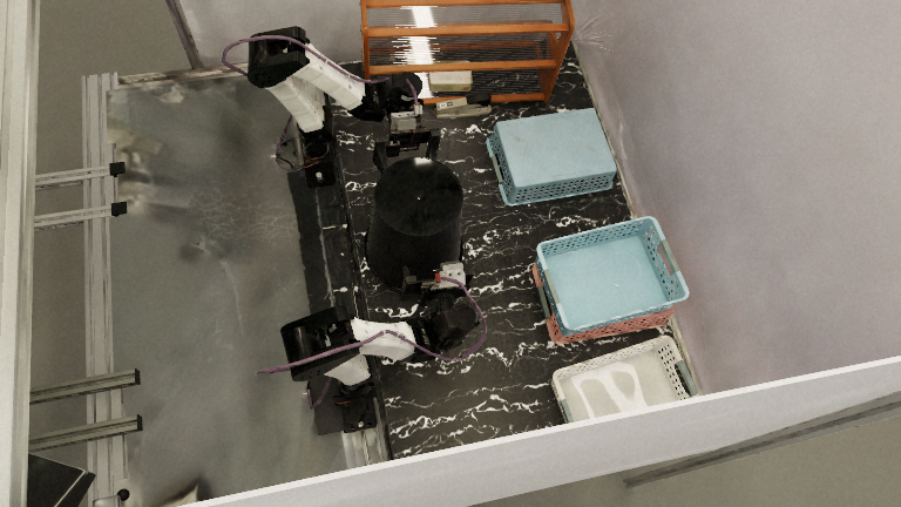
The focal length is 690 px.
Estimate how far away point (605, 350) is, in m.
1.620
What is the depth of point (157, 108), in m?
1.774
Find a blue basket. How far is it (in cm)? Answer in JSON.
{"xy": [521, 146], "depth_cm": 172.6}
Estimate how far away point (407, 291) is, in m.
1.415
